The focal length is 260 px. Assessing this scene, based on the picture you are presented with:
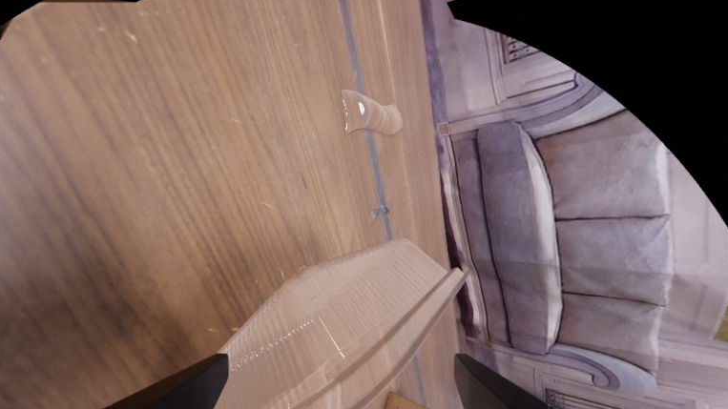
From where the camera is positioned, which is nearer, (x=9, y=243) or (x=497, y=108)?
(x=9, y=243)

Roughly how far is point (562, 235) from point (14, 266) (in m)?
0.659

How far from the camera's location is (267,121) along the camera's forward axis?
21.6cm

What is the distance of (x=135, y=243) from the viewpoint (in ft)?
0.477

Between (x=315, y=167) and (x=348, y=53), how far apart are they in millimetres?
152

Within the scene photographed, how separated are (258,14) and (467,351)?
0.920 meters

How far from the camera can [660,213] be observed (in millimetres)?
417

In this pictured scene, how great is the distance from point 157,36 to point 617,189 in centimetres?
62.7

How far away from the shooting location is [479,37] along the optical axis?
1.514ft

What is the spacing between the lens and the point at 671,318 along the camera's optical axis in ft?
1.586

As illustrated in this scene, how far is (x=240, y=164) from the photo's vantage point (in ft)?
0.645

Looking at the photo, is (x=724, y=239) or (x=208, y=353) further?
(x=724, y=239)

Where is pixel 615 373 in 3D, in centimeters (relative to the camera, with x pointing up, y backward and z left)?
(-37.4, -57.4, -55.8)

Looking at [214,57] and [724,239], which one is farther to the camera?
[724,239]

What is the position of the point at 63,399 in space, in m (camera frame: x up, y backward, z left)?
(-0.093, -0.124, 0.144)

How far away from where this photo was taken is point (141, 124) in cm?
14.7

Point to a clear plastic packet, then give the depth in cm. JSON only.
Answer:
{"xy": [362, 112], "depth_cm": 31.0}

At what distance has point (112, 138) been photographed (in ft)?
0.448
